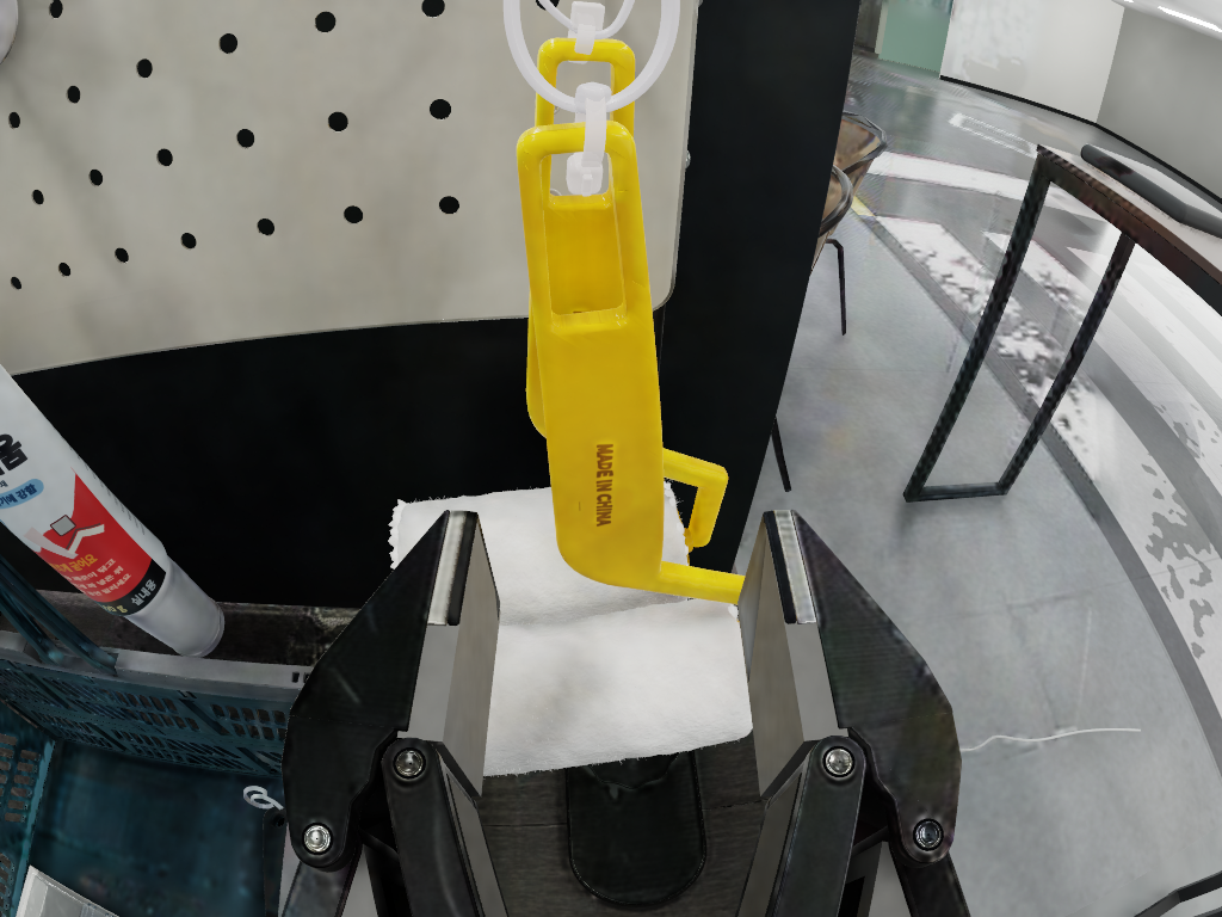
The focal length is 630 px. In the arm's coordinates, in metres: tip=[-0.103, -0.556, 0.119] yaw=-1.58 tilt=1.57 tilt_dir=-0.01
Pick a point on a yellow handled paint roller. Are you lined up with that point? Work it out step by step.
Yellow handled paint roller: pixel (609, 510)
Spot straight below the gripper: (611, 689)
Offset right in the picture ≈ -0.002 m
Offset up in the picture ≈ 0.014 m
Picture right, in the arm's axes = (cos(yaw), sin(yaw)) = (cos(-1.58), sin(-1.58)) = (-0.009, -1.000)
Picture up, in the arm's axes = (-sin(yaw), cos(yaw)) = (1.000, -0.009)
Move = offset right × picture right + offset up × picture up = -0.002 × (-0.009, -1.000) + 0.014 × (1.000, -0.009) = (0.014, 0.002) m
Target = tip + move = (-0.103, -0.556) + (0.014, 0.002) = (-0.089, -0.554) m
Distance to move = √(0.014² + 0.002²) = 0.014 m
Lined up (within 0.02 m)? 0.014 < 0.02, so yes
